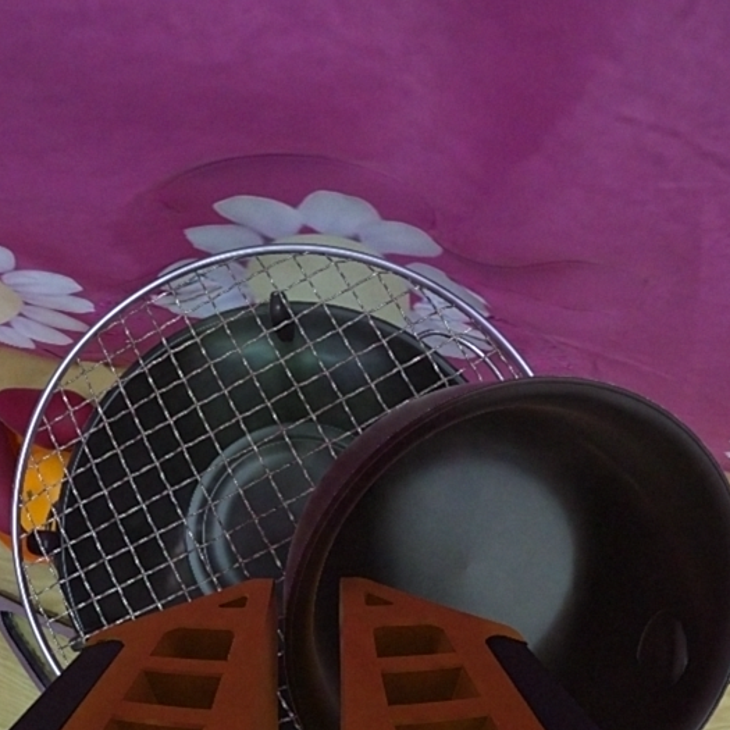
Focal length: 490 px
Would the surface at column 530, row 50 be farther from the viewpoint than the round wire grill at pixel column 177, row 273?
no
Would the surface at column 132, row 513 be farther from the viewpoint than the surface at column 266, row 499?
no
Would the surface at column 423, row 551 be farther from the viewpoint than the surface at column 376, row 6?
yes
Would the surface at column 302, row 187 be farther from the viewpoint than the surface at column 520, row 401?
yes
